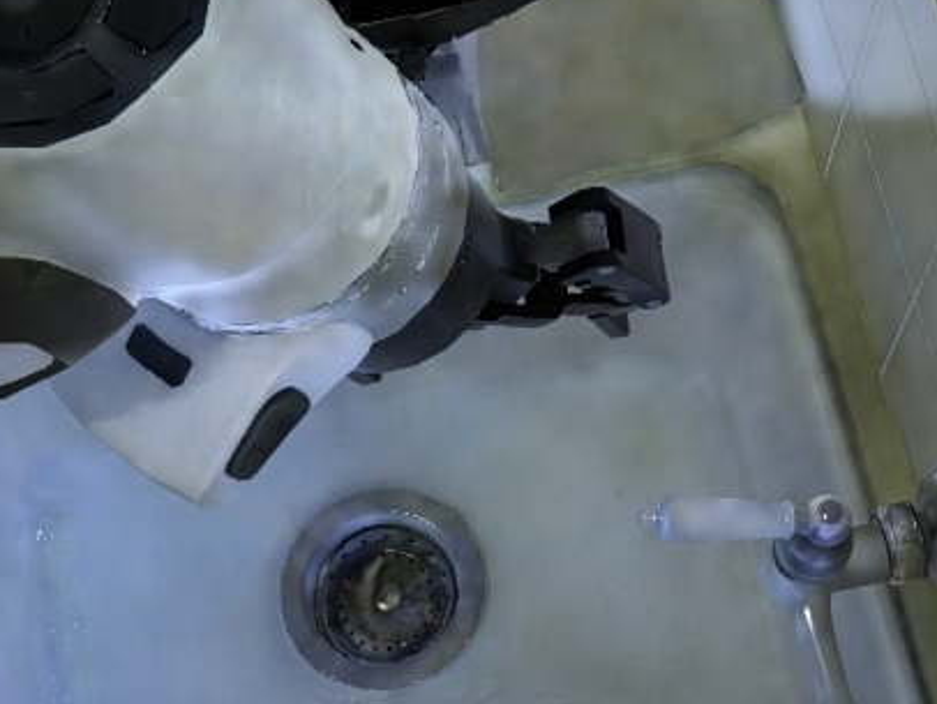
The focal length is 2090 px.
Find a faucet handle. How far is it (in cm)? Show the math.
Pixel: (758, 515)
Opposite edges: (636, 519), (851, 519)
Span in pixels = 851 − 636 = 215 px
Physical span ≈ 8.4 cm
Distance from the camera = focal length × physical span / span in pixels = 2090 × 8.4 / 215 = 81.7 cm
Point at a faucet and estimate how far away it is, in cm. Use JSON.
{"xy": [811, 608], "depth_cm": 85.2}
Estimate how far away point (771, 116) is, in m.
1.10
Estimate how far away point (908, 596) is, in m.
1.01
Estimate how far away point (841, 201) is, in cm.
106.6
